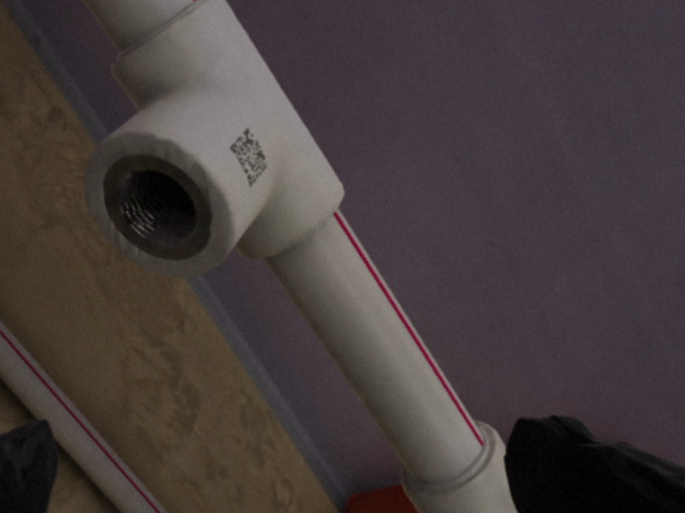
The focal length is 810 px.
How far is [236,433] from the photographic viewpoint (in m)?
0.766

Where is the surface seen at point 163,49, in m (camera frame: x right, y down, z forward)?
(-0.042, -0.048, 0.185)

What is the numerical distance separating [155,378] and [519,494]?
1.950 feet

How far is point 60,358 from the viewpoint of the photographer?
617mm

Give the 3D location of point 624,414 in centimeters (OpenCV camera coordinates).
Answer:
(25.9, 14.6, 76.3)

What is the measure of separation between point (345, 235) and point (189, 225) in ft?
0.151

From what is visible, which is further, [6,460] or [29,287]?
[29,287]

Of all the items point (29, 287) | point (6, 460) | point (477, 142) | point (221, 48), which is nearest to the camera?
point (6, 460)

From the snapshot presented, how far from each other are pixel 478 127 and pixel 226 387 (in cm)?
34.0

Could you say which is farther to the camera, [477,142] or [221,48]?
[477,142]

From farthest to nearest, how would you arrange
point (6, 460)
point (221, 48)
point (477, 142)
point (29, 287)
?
point (477, 142) > point (29, 287) > point (221, 48) > point (6, 460)

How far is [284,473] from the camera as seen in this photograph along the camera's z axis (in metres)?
0.809

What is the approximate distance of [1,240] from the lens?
0.606 metres

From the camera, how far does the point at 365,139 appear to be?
0.705 metres

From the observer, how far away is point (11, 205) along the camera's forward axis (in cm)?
62.6

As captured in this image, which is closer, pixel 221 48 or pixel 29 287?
pixel 221 48

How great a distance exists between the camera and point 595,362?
74.5cm

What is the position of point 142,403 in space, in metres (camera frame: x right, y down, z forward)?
(-0.170, 0.124, 0.675)

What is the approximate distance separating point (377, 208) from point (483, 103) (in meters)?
0.135

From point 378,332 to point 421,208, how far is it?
0.506m

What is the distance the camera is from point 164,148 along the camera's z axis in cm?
16.8

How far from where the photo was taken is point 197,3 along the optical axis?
0.191 m

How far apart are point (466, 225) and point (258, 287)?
22.4 cm
